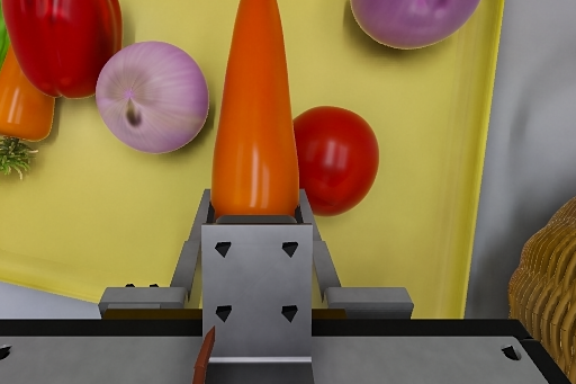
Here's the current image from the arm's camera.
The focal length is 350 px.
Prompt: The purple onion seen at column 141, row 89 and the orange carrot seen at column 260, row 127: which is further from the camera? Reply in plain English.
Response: That would be the purple onion.

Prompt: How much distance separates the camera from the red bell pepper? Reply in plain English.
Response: Approximately 24.7 cm.

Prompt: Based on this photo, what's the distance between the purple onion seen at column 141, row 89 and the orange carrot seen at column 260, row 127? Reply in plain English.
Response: About 10.3 cm, straight-line.

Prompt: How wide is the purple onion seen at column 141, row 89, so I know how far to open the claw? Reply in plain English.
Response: The purple onion seen at column 141, row 89: about 7.8 cm.

